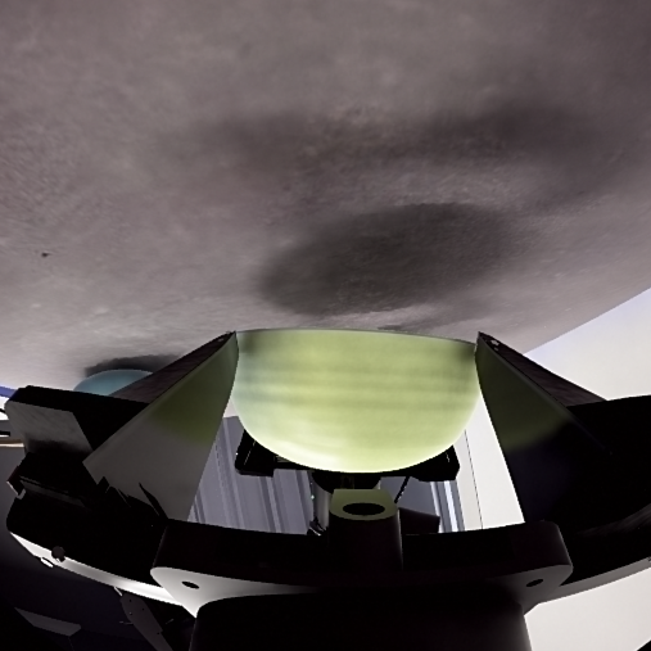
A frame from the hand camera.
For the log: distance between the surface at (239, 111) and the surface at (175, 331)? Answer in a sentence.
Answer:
Measured in 3D, the distance from the surface at (239, 111) to the surface at (175, 331) is 18.5 cm.
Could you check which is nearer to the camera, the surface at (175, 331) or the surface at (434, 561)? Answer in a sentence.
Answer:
In the depth comparison of the surface at (175, 331) and the surface at (434, 561), the closer one is the surface at (434, 561).
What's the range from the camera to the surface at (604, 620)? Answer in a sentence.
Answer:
The estimated depth of the surface at (604, 620) from the camera is 40.8 cm.
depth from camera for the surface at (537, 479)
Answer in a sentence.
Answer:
Seen from the camera, the surface at (537, 479) lies at a depth of 8.7 cm.
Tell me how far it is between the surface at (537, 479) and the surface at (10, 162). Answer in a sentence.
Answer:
The distance from the surface at (537, 479) to the surface at (10, 162) is 17.9 cm.
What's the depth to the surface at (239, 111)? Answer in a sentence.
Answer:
The surface at (239, 111) lies at roughly 8.5 cm from the camera.
